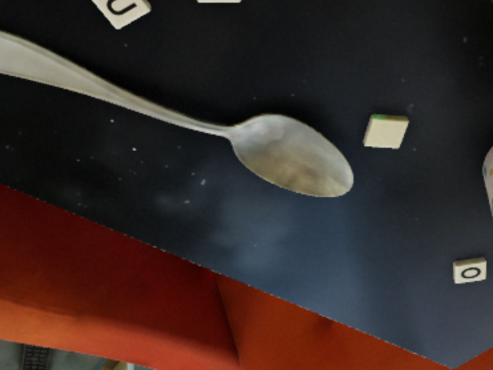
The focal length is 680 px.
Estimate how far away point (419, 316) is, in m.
0.46
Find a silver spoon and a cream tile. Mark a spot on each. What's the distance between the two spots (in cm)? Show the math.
Silver spoon: pixel (319, 171), depth ≈ 34.8 cm
Cream tile: pixel (386, 136), depth ≈ 34.2 cm
Difference across the image ≈ 3.7 cm
Depth difference = 34.8 − 34.2 = 0.6 cm
Straight-line distance = √(difference across the image² + depth difference²) = √(3.7² + 0.6²) = 3.7 cm
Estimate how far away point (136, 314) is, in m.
0.91
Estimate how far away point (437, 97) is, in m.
0.33
